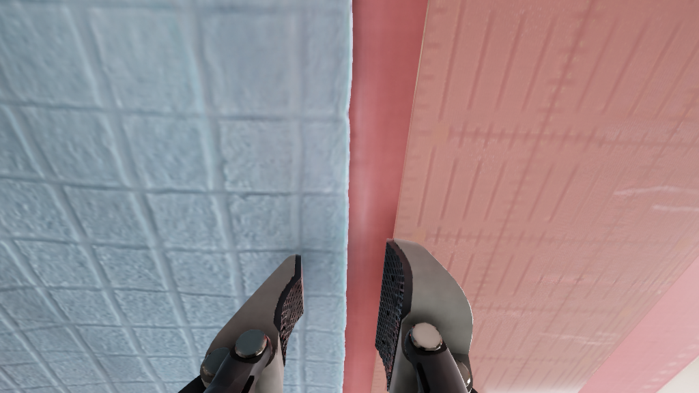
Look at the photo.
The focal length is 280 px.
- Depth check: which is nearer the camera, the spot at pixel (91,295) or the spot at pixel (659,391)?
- the spot at pixel (91,295)
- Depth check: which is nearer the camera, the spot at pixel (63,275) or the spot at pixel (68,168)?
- the spot at pixel (68,168)
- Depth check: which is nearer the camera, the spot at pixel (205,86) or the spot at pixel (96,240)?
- the spot at pixel (205,86)
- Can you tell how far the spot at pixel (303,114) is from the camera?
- 10.4 centimeters
